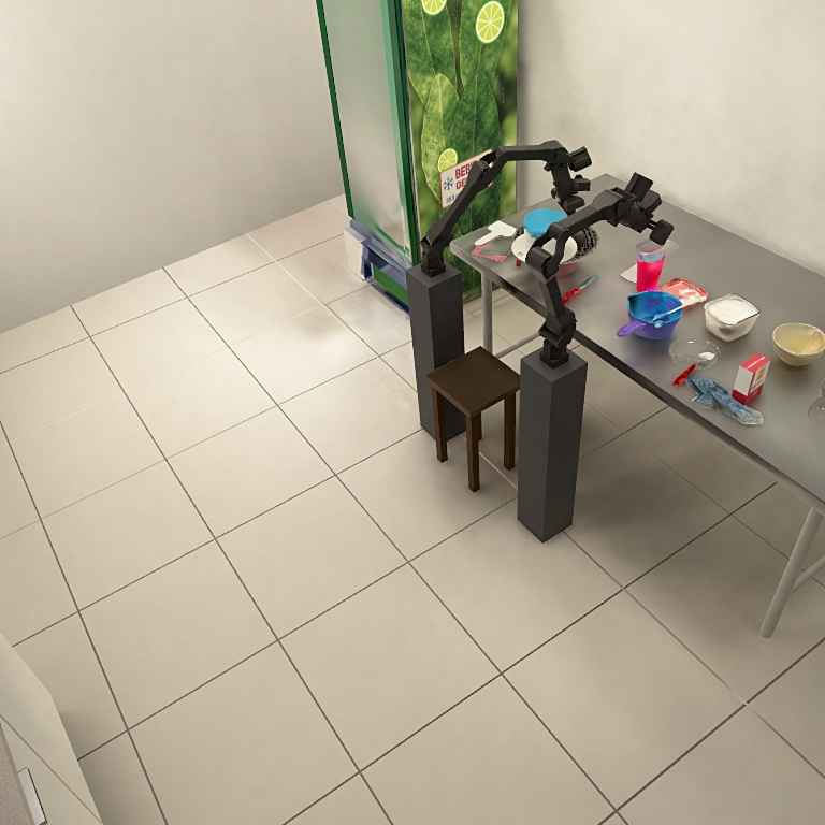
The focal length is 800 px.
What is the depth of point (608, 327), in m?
2.457
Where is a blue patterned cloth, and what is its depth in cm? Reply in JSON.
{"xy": [713, 395], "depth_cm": 217.7}
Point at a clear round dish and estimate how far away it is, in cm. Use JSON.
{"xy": [677, 350], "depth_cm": 235.0}
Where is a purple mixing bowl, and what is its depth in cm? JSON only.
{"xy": [660, 302], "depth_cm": 244.4}
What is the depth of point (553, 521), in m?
2.780
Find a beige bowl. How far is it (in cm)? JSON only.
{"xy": [800, 343], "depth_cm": 229.7}
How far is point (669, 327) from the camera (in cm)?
234.1
